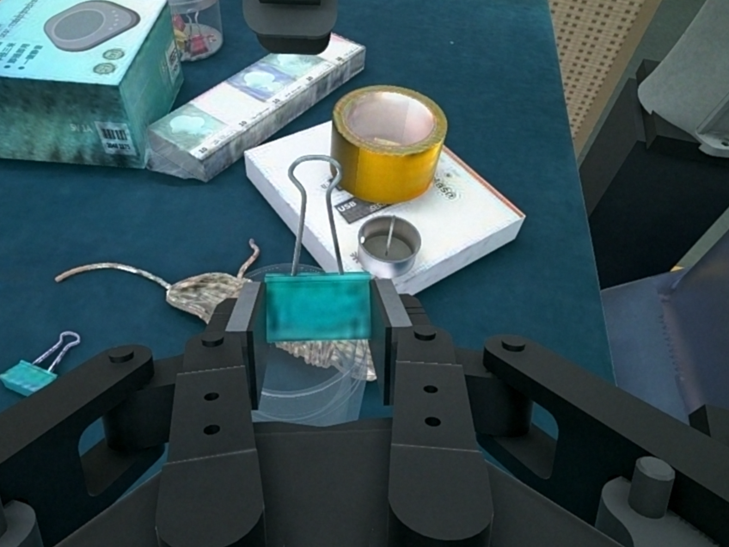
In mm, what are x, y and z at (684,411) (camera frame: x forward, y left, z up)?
(572, -345, -149)

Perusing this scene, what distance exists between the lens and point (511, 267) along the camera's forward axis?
0.468 m

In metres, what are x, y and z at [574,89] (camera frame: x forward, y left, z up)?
(1.428, -0.573, 0.505)

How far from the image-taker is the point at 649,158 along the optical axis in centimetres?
62.4

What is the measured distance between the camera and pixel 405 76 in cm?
65.0

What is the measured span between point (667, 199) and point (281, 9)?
0.673 meters

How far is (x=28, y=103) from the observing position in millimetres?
445

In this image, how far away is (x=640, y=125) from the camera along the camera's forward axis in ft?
2.061

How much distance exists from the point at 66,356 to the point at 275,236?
7.69 inches

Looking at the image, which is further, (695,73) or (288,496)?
(695,73)

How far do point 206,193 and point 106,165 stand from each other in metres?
0.111

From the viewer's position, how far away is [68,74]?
0.433 metres

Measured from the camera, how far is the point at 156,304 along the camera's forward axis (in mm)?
407

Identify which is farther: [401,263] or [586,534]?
[401,263]

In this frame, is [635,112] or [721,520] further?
[635,112]

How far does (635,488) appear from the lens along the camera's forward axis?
0.078 metres

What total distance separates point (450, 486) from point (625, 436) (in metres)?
0.038
